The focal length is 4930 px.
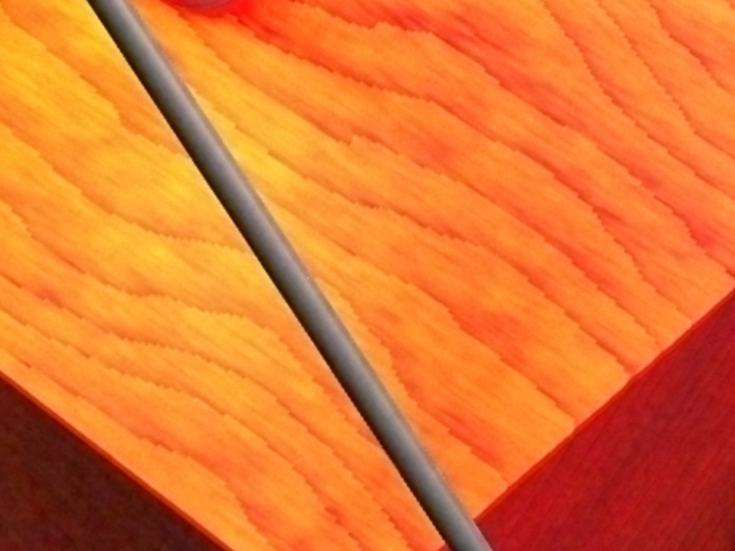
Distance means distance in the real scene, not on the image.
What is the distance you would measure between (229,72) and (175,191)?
0.058ft

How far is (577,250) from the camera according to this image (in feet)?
1.71

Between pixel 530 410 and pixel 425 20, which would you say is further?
pixel 425 20

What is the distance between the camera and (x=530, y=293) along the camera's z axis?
1.694 ft

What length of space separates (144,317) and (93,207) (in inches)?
0.62

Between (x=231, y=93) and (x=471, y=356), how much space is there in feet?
0.14

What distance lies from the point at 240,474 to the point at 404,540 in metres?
0.02

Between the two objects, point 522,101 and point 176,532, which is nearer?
point 176,532

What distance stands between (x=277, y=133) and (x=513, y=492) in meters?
0.05

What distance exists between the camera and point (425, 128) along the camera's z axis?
20.87 inches

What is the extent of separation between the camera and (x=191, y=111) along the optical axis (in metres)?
0.24

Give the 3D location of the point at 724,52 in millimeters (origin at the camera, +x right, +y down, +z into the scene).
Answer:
(39, -24, 539)

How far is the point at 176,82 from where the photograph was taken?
243mm

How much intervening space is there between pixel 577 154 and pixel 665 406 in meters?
0.03

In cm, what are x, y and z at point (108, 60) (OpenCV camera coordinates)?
(-2.8, -2.3, 53.5)

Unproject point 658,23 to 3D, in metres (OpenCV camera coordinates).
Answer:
(0.032, -0.028, 0.541)

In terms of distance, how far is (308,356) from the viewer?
0.51m

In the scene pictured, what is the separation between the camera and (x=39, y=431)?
0.51m

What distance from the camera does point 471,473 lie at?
19.74 inches

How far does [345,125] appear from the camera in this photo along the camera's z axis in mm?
530

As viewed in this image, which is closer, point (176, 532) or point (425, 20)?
point (176, 532)
